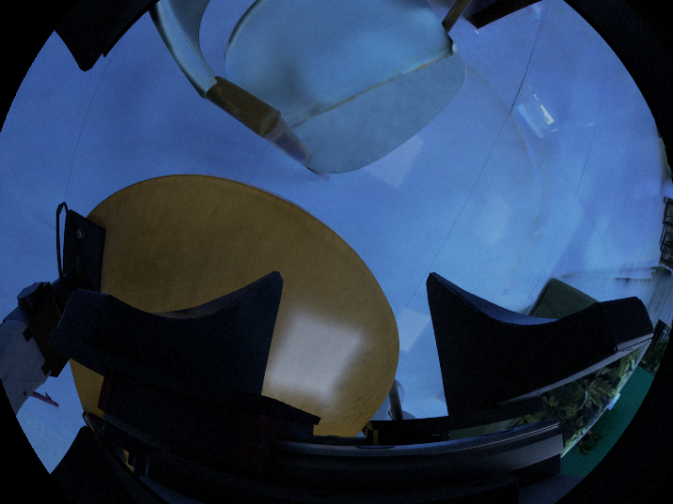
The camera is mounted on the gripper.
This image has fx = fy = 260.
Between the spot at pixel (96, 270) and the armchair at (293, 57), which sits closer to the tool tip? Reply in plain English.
The spot at pixel (96, 270) is nearest.
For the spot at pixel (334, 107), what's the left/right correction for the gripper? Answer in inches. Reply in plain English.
For the spot at pixel (334, 107): 1.8 inches left.
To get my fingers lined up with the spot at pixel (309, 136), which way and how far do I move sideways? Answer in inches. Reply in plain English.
3.4 inches left.
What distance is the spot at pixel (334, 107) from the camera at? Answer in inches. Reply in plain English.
Looks like 15.9 inches.
